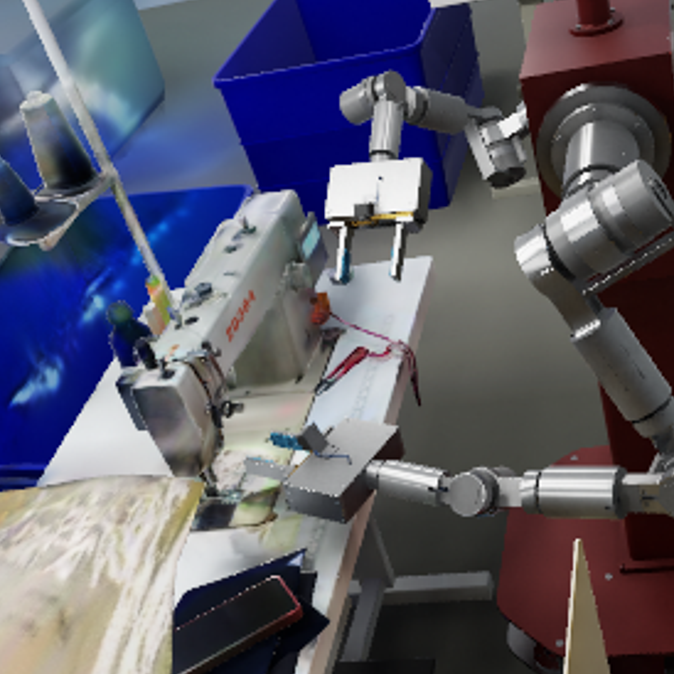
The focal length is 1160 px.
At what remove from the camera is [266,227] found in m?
1.775

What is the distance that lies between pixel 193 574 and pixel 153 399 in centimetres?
22.7

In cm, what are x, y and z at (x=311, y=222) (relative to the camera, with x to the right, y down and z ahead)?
(-3.8, -18.1, 190.3)

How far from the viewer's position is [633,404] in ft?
4.023

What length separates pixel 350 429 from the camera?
58.06 inches

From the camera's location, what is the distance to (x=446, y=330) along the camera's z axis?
3.221 meters

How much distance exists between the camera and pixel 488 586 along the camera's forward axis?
227.6cm

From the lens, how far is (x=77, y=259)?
10.364 feet

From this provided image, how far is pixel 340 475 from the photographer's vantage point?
4.573 feet

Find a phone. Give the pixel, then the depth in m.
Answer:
(259, 623), 1.315 m

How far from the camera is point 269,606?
133.5 centimetres

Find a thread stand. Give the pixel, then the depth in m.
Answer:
[50,225], 1.807 m

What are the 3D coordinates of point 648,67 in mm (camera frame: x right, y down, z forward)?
(355, -305, 1325)
